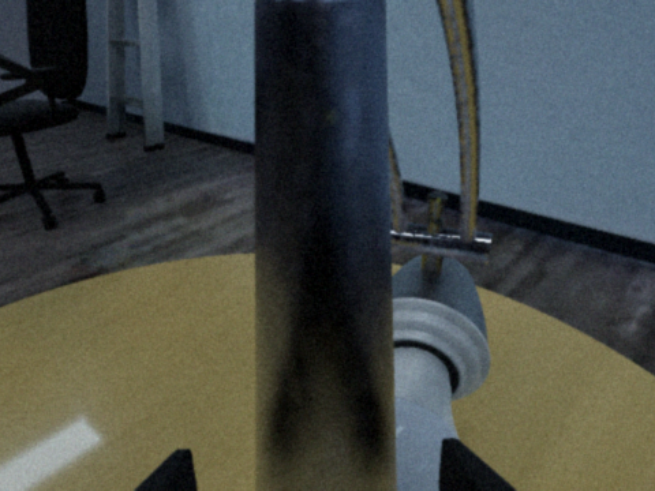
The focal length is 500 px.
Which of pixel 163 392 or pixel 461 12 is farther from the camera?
pixel 163 392

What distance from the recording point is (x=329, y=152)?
0.068 m

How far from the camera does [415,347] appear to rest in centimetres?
19.5

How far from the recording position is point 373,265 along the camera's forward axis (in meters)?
0.078

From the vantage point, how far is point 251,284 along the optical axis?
451 mm

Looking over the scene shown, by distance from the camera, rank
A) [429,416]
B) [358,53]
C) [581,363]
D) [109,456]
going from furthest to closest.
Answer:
[581,363] > [109,456] > [429,416] > [358,53]

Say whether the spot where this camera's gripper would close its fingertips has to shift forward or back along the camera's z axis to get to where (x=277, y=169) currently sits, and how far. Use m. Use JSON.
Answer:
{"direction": "back", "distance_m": 0.033}

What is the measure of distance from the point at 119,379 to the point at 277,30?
0.331 meters

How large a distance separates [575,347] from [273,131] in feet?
1.204

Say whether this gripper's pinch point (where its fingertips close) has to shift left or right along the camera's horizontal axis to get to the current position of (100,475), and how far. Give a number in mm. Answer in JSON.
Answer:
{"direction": "left", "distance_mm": 123}

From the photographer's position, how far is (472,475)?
0.085 metres

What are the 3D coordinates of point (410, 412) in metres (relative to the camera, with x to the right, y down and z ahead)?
(0.026, 0.053, 0.158)

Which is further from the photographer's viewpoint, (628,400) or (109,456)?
(628,400)

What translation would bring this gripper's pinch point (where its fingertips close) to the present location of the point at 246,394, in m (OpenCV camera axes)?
(-0.052, 0.052, 0.223)

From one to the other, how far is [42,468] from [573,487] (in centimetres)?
29.0

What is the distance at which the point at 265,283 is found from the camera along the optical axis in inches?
3.19

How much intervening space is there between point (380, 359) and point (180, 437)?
0.250m

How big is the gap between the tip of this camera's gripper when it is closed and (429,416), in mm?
66

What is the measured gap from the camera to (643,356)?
1.454 meters

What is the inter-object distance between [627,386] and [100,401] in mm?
348

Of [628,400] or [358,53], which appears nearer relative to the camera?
[358,53]

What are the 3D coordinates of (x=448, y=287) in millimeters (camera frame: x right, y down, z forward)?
(50, 17, 207)

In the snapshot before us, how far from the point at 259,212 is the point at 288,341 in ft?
0.072

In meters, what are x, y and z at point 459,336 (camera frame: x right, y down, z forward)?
(0.051, 0.035, 0.192)

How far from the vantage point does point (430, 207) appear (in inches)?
7.71

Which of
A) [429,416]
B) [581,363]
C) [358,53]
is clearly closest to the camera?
[358,53]

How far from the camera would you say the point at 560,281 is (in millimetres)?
1831
